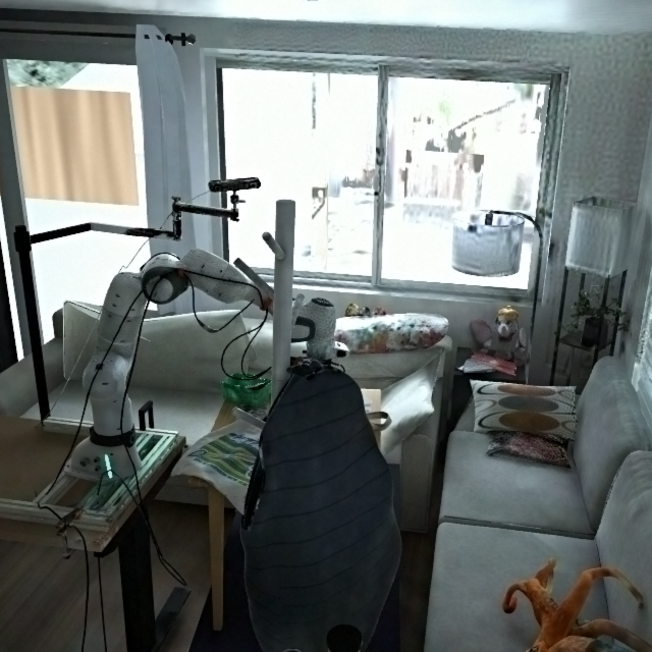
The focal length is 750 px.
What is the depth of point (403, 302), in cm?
396.2
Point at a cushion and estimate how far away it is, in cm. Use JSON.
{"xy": [536, 443], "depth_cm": 316.3}
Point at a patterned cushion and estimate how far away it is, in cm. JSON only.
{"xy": [492, 415], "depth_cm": 334.7}
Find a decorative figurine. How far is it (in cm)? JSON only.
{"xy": [505, 328], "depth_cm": 376.1}
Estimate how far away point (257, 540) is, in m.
1.504
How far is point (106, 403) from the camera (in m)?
2.138
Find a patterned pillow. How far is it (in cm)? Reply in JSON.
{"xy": [379, 338], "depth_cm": 366.2}
